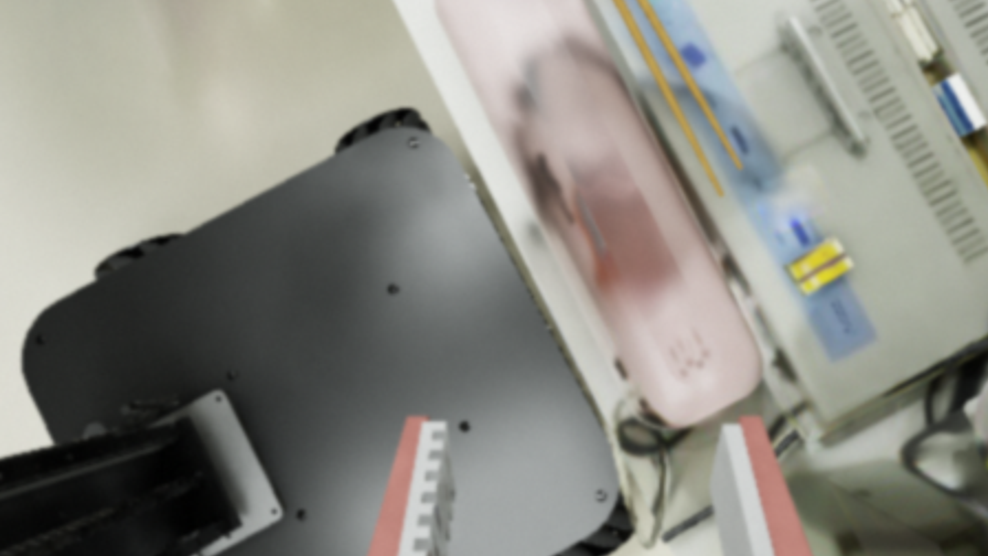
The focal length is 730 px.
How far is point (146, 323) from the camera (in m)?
0.889
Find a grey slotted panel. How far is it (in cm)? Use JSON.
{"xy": [881, 186], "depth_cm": 46.2}
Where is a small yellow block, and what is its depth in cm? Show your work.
Position in the image: (817, 274)
Endpoints: (794, 282), (843, 249)
Span in pixels = sqrt((843 - 794)^2 + (282 - 249)^2) = 59 px
Real span ≈ 3.7 cm
Distance = focal length * real span / span in pixels = 730 * 3.7 / 59 = 45.8 cm
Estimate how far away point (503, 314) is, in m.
0.887
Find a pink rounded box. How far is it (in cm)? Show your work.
Position in the image: (532, 109)
Endpoints: (531, 210), (659, 146)
Span in pixels = sqrt((659 - 531)^2 + (210 - 146)^2) = 143 px
Real span ≈ 9.2 cm
Distance = focal length * real span / span in pixels = 730 * 9.2 / 143 = 47.0 cm
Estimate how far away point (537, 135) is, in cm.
45.7
